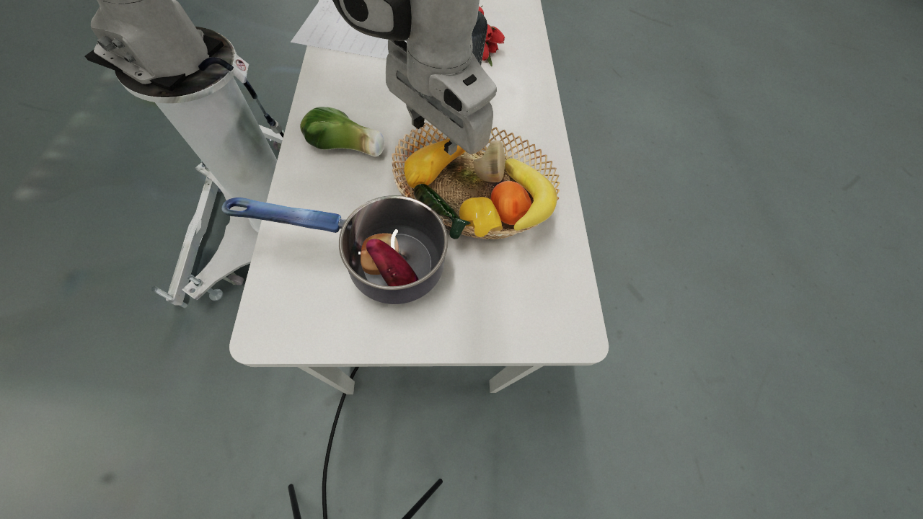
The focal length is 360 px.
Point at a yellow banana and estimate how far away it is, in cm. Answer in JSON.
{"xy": [541, 202], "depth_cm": 59.4}
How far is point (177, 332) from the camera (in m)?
1.247
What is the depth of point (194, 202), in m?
1.471
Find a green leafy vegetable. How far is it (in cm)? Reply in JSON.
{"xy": [345, 134], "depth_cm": 69.0}
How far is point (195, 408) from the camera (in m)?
1.153
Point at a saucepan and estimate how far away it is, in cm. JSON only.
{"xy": [388, 215], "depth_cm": 62.4}
